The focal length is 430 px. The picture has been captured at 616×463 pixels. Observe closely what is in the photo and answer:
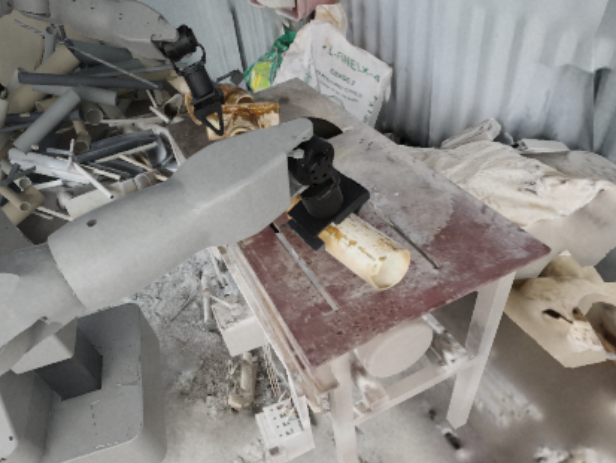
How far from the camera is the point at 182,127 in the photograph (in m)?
1.261

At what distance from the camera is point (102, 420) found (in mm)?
1091

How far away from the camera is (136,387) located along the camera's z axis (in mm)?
1159

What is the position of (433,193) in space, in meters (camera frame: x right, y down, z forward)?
(0.243, -0.073, 0.902)

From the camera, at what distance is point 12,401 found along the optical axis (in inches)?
39.19

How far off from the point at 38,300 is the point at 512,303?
0.971m

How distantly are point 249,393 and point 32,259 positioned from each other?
1062mm

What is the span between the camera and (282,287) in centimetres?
75.8

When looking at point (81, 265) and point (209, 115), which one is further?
point (209, 115)

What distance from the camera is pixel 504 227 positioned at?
0.809 m

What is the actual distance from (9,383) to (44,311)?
2.818 ft

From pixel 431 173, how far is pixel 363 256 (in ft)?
1.203

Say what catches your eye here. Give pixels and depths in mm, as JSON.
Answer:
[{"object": "beige sack", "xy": [540, 303], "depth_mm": 1029}, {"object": "white sack", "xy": [360, 88], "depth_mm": 1610}]

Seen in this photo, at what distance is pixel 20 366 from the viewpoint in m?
0.985

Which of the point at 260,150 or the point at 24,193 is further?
the point at 24,193

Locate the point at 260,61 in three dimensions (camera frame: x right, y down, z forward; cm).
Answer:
(-22.1, -75.1, 196.5)

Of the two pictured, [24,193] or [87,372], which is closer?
[87,372]

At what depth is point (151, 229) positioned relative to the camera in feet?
1.452
